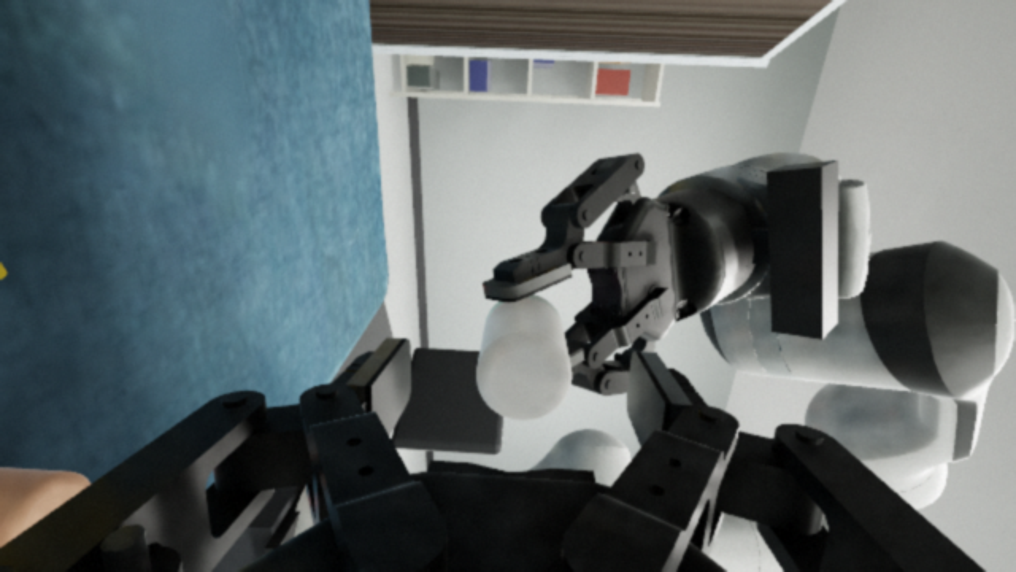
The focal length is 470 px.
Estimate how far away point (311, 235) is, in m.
0.529
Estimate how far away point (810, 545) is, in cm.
9.5
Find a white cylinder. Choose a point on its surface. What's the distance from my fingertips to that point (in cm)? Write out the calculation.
Where the fingertips would meet: at (519, 370), depth ≈ 15.4 cm
White cylinder: at (532, 351), depth ≈ 15.7 cm
Forward = object depth − fingertip depth = 15.7 − 15.4 = 0.3 cm
Right of the fingertips ≈ 0.5 cm
Down from the fingertips ≈ -0.6 cm
Straight-line distance = √(forward² + right² + down²) = √(0.3² + 0.5² + (-0.6)²) = 0.8 cm
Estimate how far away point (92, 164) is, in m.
0.258
